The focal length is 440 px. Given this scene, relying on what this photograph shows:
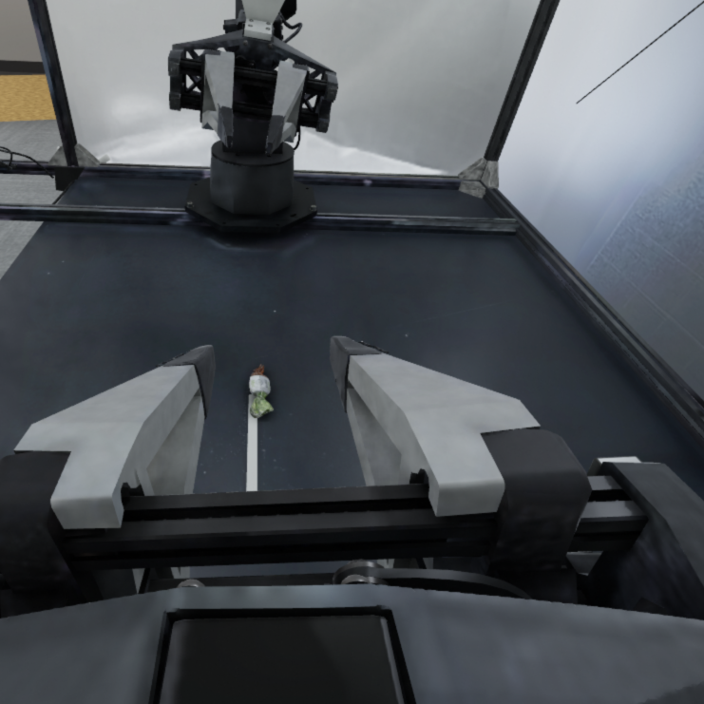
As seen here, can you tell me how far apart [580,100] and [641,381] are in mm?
376

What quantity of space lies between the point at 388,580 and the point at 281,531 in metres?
0.020

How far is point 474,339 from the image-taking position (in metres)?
0.557

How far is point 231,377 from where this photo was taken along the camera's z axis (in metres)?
0.439

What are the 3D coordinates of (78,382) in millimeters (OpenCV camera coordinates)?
(-275, 31, 393)

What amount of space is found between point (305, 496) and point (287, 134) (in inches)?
14.76

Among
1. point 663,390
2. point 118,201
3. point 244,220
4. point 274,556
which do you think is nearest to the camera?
point 274,556

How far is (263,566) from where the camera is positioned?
12.35 inches

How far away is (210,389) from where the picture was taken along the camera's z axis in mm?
149

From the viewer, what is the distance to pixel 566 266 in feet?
2.262

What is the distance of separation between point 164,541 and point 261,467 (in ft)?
1.005

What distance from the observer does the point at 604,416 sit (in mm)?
500

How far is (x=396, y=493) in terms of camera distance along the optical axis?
0.089 m

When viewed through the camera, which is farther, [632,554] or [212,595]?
[632,554]

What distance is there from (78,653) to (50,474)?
3.5 centimetres

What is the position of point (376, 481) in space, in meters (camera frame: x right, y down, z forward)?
(0.004, 0.035, 0.124)

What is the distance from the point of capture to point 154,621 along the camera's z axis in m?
0.051

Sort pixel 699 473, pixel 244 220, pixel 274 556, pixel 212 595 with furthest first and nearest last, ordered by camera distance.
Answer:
pixel 244 220
pixel 699 473
pixel 274 556
pixel 212 595

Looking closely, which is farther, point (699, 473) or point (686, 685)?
point (699, 473)

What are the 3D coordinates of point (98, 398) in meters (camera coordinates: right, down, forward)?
(-0.062, 0.012, 0.097)

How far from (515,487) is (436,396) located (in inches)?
1.01

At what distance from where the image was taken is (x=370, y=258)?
2.160 ft
